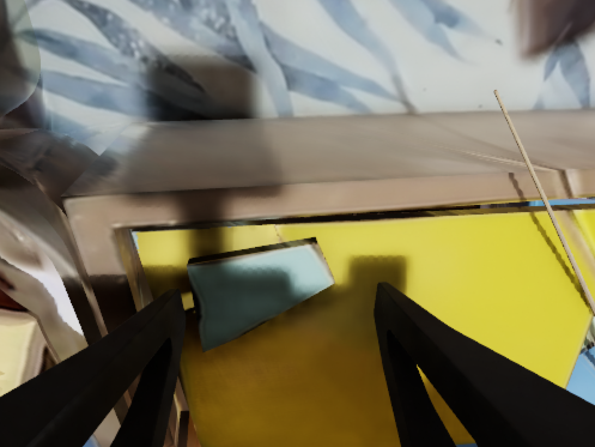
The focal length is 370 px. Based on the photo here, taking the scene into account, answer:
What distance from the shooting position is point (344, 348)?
139 millimetres

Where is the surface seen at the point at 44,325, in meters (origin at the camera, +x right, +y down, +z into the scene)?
(-0.102, 0.041, 0.150)

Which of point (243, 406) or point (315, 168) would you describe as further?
point (243, 406)

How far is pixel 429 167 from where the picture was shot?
115 millimetres

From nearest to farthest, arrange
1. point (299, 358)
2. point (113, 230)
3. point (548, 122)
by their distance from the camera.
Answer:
point (113, 230)
point (299, 358)
point (548, 122)

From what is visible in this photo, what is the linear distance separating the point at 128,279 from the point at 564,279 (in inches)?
5.80

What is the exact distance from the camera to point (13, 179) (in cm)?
9.7

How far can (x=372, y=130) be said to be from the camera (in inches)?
6.15

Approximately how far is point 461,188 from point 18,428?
0.374 feet

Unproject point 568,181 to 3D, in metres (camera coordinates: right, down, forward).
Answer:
(0.085, -0.013, 0.115)

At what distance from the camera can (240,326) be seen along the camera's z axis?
0.13 metres

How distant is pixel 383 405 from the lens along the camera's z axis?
152mm

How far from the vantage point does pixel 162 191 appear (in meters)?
0.10

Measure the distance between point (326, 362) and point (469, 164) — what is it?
8.8 cm

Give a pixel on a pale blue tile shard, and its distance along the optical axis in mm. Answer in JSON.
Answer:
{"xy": [289, 277], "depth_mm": 120}

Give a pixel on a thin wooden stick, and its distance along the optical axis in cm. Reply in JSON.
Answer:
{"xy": [562, 240], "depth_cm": 11.4}

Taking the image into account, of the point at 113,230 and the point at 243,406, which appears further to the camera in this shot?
the point at 243,406

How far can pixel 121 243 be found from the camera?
0.11m

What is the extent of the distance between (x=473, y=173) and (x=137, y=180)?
0.10m
